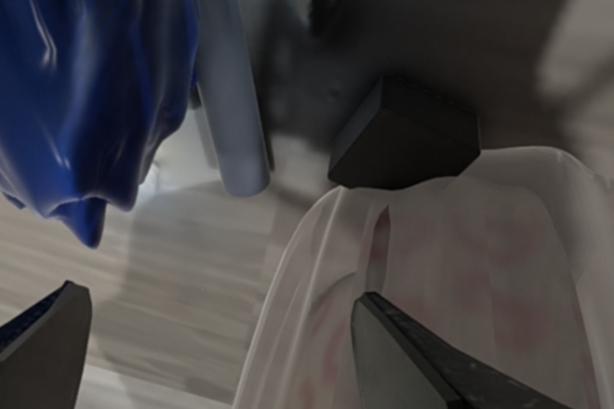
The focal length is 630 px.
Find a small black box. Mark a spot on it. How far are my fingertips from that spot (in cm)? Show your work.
Where the fingertips would meet: pixel (218, 284), depth ≈ 14.1 cm
Small black box: pixel (415, 129), depth ≈ 24.6 cm
Ahead = object depth − fingertip depth = 24.6 − 14.1 = 10.5 cm
Right of the fingertips ≈ 7.6 cm
Down from the fingertips ≈ -3.6 cm
Total distance = √(ahead² + right² + down²) = √(10.5² + 7.6² + (-3.6)²) = 13.5 cm
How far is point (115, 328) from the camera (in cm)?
47.9
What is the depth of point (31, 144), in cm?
14.6
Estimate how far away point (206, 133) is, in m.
0.31
